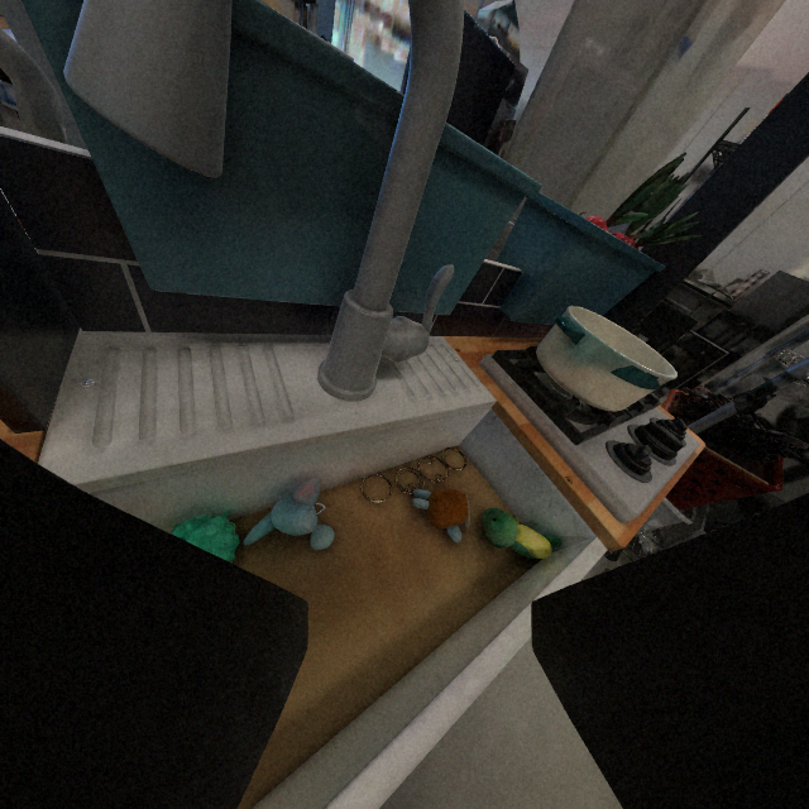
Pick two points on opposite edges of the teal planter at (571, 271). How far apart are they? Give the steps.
Real span ≈ 13.3 cm
Edge pixels: (542, 323), (598, 226)
Span in the image = √((598 − 542)² + (323 − 226)²) = 112 px
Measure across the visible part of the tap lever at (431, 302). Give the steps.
Real span ≈ 4.7 cm
Edge pixels: (422, 325), (447, 265)
Span in the image = √((447 − 422)² + (325 − 265)²) = 65 px
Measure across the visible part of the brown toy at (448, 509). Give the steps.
Real span ≈ 6.0 cm
Edge pixels: (421, 489), (470, 525)
Span in the image = √((470 − 421)² + (525 − 489)²) = 61 px
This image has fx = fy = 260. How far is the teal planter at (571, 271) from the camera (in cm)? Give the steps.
Depth = focal length × real span ÷ span in the image = 260 × 13.3 ÷ 112 = 30.9 cm
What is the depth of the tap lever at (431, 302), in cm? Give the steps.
Depth = focal length × real span ÷ span in the image = 260 × 4.7 ÷ 65 = 18.8 cm
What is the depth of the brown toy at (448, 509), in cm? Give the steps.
Depth = focal length × real span ÷ span in the image = 260 × 6.0 ÷ 61 = 25.6 cm
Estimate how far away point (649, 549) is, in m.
0.816
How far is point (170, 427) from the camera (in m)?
0.150
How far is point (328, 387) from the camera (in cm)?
20.6
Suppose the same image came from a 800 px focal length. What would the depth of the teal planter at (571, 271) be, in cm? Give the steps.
Depth = focal length × real span ÷ span in the image = 800 × 13.3 ÷ 112 = 95.0 cm
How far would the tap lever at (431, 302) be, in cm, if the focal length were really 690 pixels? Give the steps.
Depth = focal length × real span ÷ span in the image = 690 × 4.7 ÷ 65 = 49.9 cm
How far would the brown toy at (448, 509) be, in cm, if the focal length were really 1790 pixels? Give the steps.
Depth = focal length × real span ÷ span in the image = 1790 × 6.0 ÷ 61 = 176.1 cm
